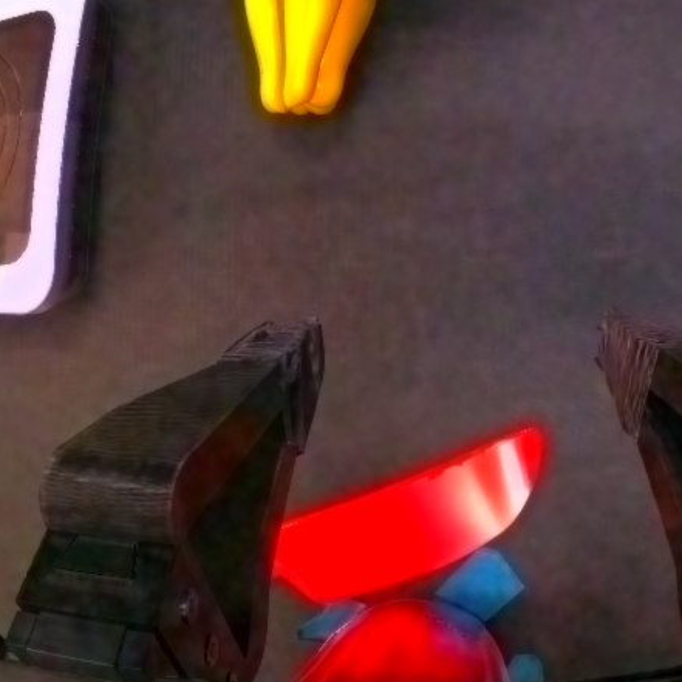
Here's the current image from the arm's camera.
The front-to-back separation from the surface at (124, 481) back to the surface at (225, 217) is 185 millimeters.
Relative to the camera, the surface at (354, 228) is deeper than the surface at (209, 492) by 161 millimeters.
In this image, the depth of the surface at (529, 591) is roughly 237 millimeters.
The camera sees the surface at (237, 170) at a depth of 262 millimeters.
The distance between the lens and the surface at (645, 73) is 216 millimeters.
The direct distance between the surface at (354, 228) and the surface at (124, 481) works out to 184 millimeters.
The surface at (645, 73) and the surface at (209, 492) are 221 millimeters apart.
